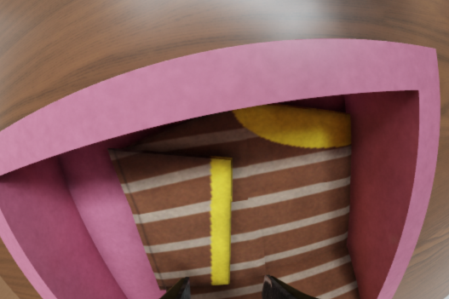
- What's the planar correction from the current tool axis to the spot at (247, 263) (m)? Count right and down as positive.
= [+0.021, +0.021]
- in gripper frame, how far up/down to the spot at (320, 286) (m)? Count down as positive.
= +0.044
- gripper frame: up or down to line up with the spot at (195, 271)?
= down
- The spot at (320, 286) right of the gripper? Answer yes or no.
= yes
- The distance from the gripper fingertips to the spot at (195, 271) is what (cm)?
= 6.0
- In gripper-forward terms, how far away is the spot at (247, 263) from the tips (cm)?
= 5.3
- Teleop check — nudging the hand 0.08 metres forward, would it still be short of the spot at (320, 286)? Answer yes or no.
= no
